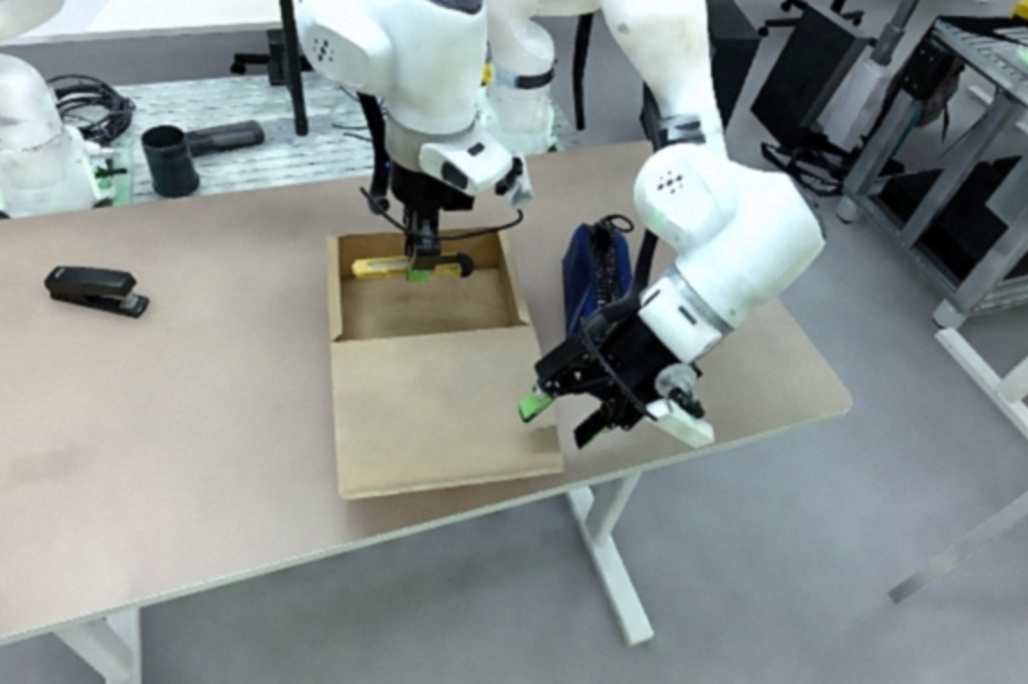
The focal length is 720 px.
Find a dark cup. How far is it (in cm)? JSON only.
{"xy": [167, 165], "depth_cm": 123.3}
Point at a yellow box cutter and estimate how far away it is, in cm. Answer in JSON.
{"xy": [366, 267], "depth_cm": 86.4}
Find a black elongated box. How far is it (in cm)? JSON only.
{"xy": [242, 136], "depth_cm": 136.8}
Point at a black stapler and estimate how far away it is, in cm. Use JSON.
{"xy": [76, 287], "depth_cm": 90.3}
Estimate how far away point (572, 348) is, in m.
0.707
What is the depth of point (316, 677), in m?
1.467
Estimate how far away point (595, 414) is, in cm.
80.2
